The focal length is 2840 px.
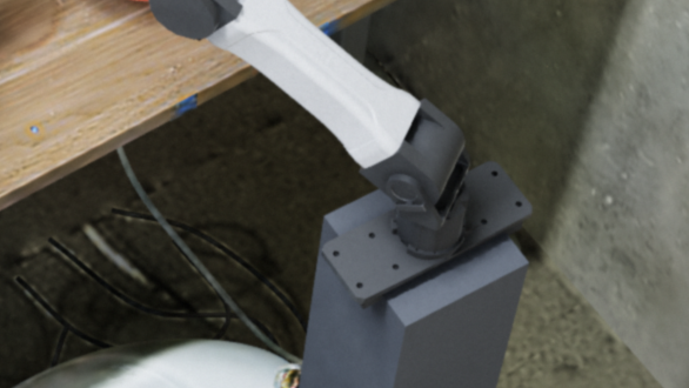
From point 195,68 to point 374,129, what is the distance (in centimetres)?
29.9

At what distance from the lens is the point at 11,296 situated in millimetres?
3600

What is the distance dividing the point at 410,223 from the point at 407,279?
55 millimetres

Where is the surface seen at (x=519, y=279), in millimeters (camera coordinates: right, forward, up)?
(165, 2693, -81)

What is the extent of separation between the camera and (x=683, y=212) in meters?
3.35

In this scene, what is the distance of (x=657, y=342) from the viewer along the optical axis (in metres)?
3.56

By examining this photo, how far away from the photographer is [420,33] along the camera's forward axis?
12.168ft

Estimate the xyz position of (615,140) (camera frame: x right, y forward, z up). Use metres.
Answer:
(0.324, 3.408, 0.064)

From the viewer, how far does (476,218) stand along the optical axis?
2.68m

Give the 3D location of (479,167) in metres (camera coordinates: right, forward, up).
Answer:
(0.128, 2.708, 0.025)

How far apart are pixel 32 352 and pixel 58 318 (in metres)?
0.06

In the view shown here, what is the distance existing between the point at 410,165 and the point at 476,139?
1.19 m

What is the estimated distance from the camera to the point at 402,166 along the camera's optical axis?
8.340 feet

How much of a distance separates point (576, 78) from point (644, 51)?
178 mm

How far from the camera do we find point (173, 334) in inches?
141.33

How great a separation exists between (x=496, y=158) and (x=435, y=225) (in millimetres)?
1123

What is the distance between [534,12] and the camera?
11.237ft

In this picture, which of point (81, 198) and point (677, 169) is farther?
point (81, 198)

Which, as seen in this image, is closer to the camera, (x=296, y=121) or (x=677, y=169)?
(x=677, y=169)

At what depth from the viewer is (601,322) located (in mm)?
3655
